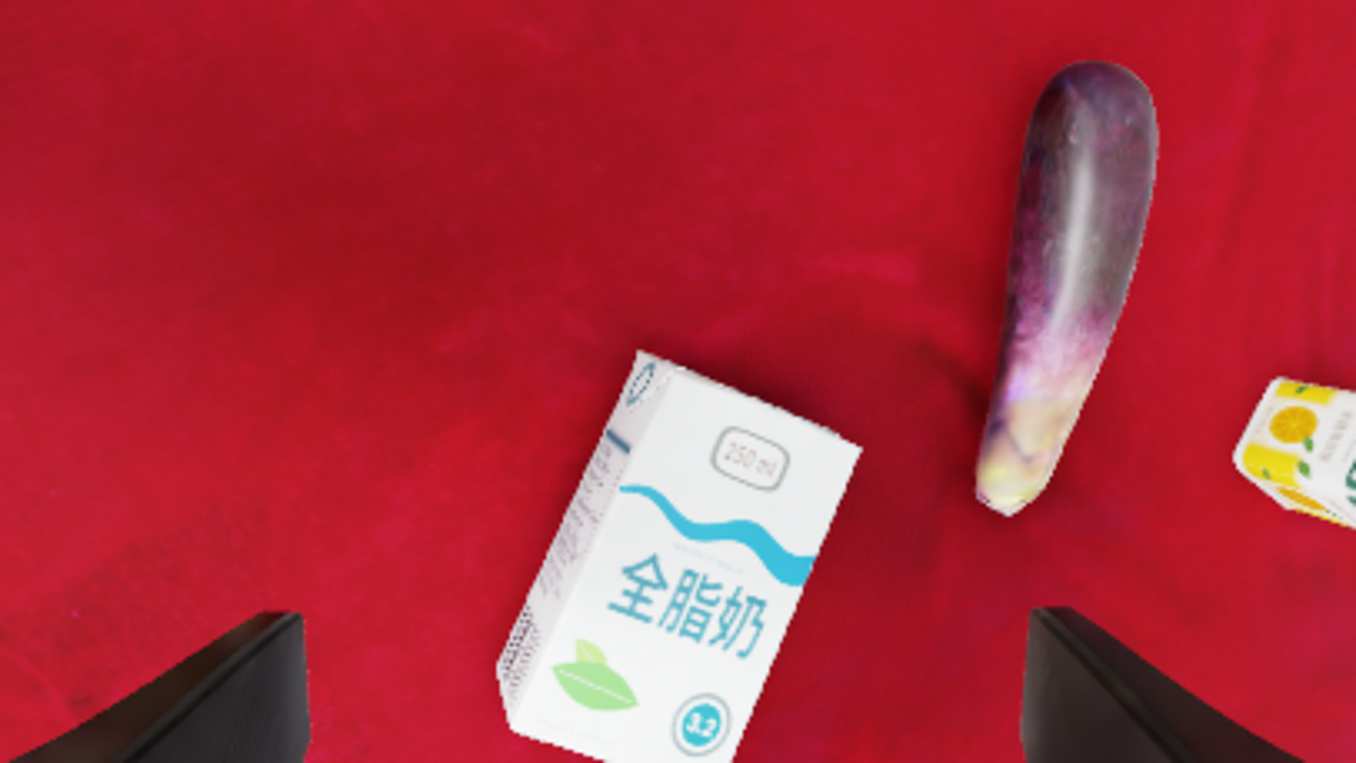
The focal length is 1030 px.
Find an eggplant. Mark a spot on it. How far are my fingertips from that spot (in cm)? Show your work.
Where the fingertips would meet: pixel (665, 680), depth ~ 14.6 cm
Eggplant: pixel (1081, 264), depth ~ 33.7 cm
Forward = object depth - fingertip depth = 33.7 - 14.6 = 19.1 cm
Right of the fingertips ~ 12.8 cm
Down from the fingertips ~ -5.3 cm
Total distance = sqrt(forward**2 + right**2 + down**2) = sqrt(19.1**2 + 12.8**2 + (-5.3)**2) = 23.6 cm
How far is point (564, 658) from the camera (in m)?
0.280
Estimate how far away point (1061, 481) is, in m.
0.383
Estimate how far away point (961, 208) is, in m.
0.365
